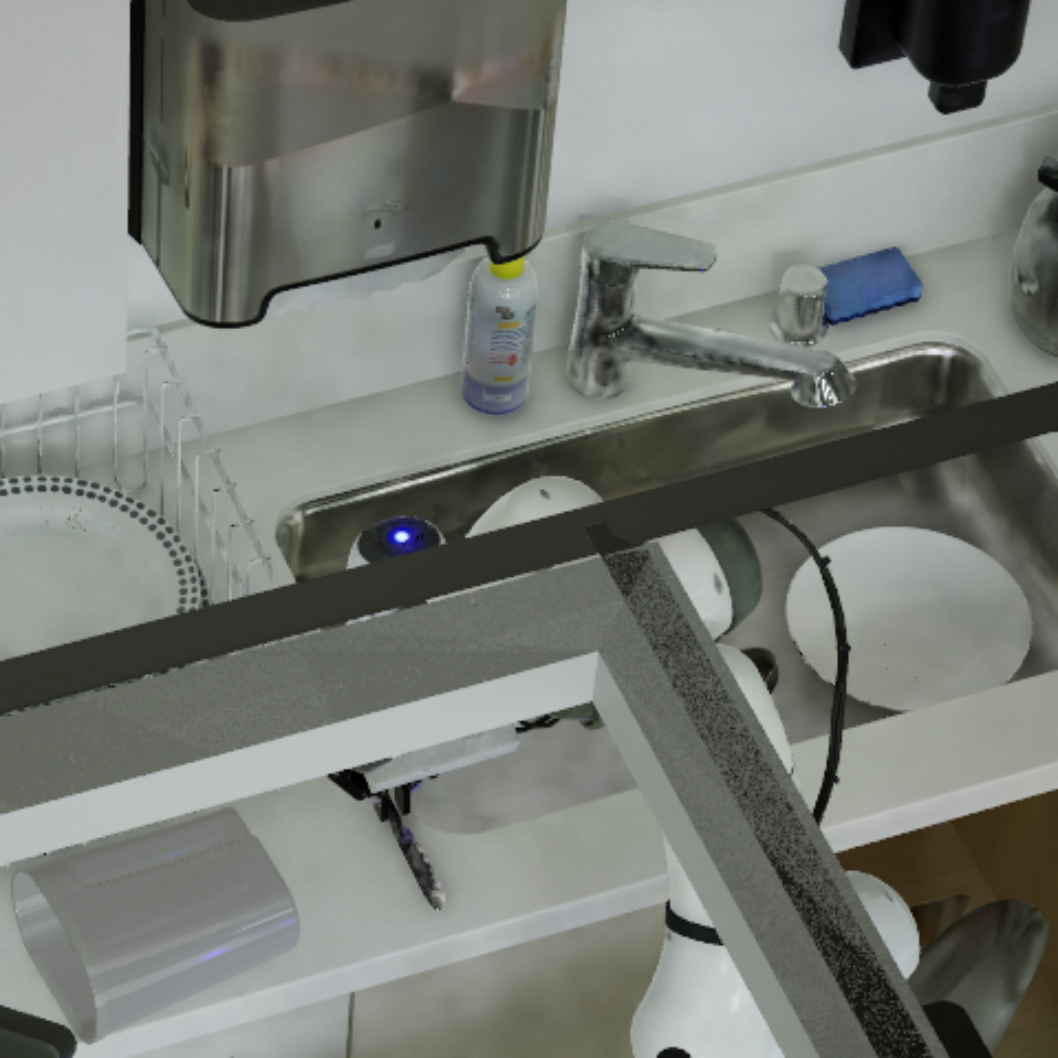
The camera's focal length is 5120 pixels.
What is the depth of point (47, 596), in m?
4.568
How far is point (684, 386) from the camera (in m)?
4.871
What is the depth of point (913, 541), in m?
4.918
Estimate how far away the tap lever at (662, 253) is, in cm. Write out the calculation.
Actual size ~ 12.4 cm
Opposite edges: (581, 253), (716, 253)
Apparent size = 716 - 581 = 135 px
Depth = focal length * actual size / apparent size = 5120 * 12.4 / 135 = 470.3 cm
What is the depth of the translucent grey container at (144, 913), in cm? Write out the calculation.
Actual size ~ 22.2 cm
Opposite edges: (35, 965), (268, 854)
Apparent size = sqrt((268 - 35)**2 + (965 - 854)**2) = 258 px
Depth = focal length * actual size / apparent size = 5120 * 22.2 / 258 = 440.6 cm
